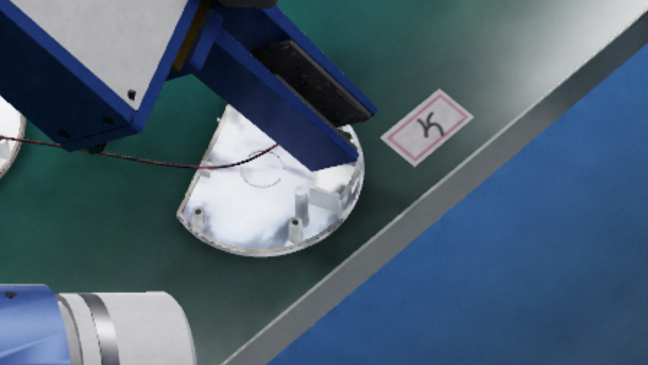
Q1. In this picture, how far from the camera is point x=375, y=299 (inches)? A rough figure will do.
A1. 79

Q2. How far does the camera sit from point x=441, y=306 (inches)? A rough figure will do.
A2. 79

Q3. State how much farther from the camera point x=476, y=207 is than point x=133, y=138. Give it in inches. A rough figure will do.
A3. 35

